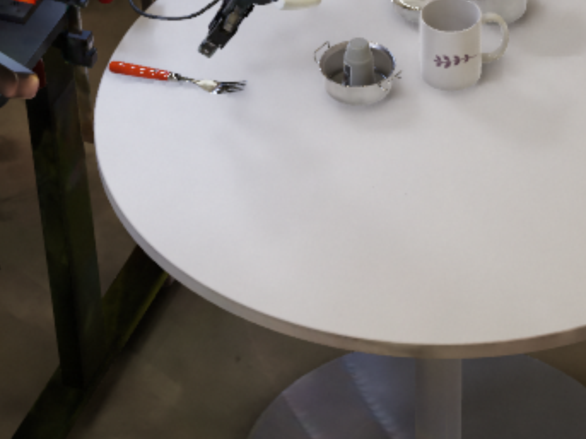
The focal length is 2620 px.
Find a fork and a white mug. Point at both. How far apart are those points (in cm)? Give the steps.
Fork: pixel (135, 69), depth ≈ 353.4 cm
White mug: pixel (445, 57), depth ≈ 344.9 cm
Gap across the image ≈ 41.0 cm
Depth gap = 353.4 - 344.9 = 8.5 cm
Total distance = sqrt(gap across the image^2 + depth gap^2) = sqrt(41.0^2 + 8.5^2) = 41.9 cm
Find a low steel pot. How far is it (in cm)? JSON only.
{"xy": [330, 69], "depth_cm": 351.7}
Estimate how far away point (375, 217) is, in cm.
329.0
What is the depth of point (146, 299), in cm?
417.5
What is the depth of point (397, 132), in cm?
342.1
